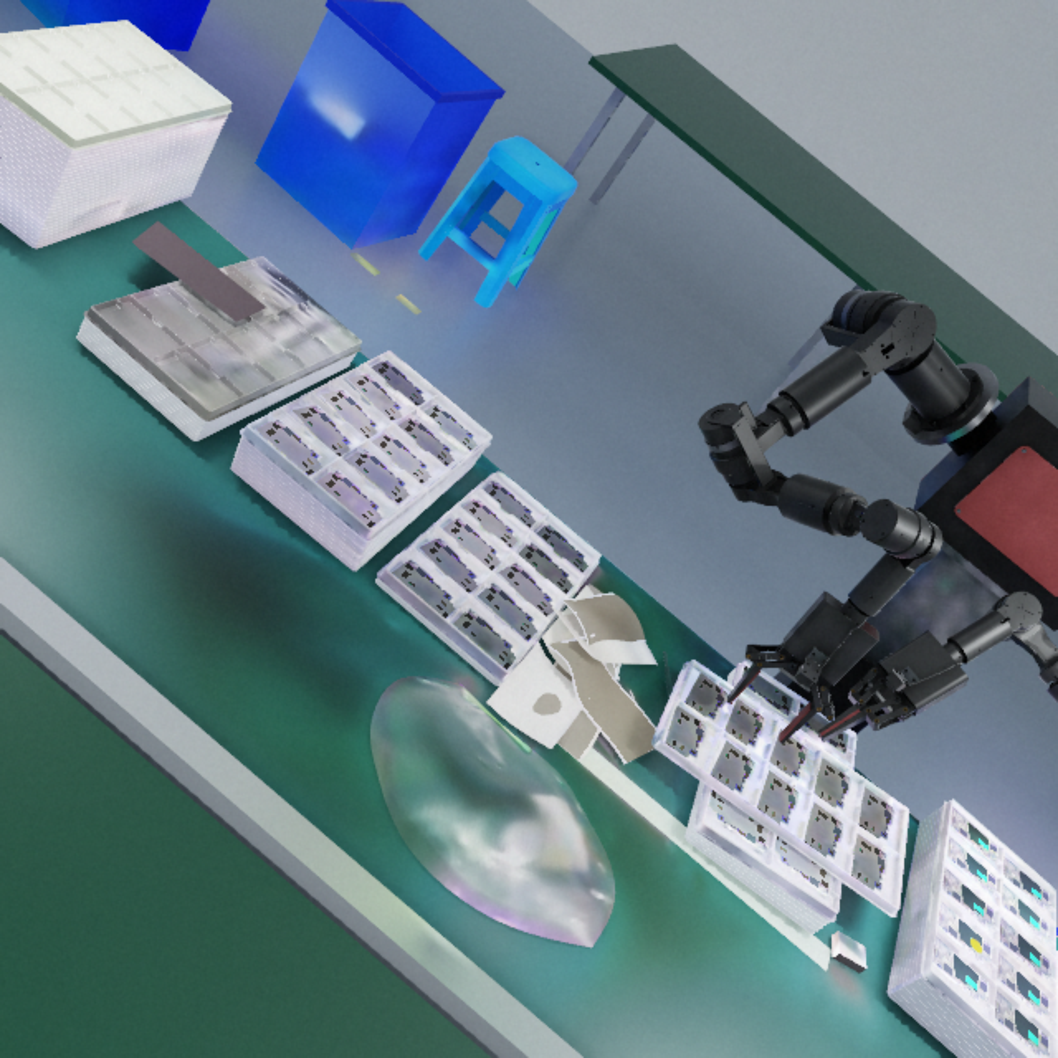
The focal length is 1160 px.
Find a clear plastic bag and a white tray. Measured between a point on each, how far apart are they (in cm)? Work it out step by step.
Clear plastic bag: at (533, 875), depth: about 135.5 cm
White tray: at (893, 872), depth: about 165.6 cm
Offset across the image: about 52.1 cm
Depth offset = 165.6 - 135.5 = 30.1 cm
Straight-line distance = sqrt(offset across the image^2 + depth offset^2) = sqrt(52.1^2 + 30.1^2) = 60.2 cm
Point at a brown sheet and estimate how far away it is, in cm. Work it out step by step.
Location: (590, 676)
Opposite edges: (560, 641), (645, 753)
Size in the image = sqrt((645 - 560)^2 + (753 - 641)^2) = 141 px
True size: about 19.7 cm
Distance from the camera = focal length * true size / size in the image = 1160 * 19.7 / 141 = 162.1 cm
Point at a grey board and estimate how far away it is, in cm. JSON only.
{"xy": [820, 840], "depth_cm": 162.2}
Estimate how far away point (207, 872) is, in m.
1.14
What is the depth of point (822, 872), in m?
1.60
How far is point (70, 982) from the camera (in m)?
0.99
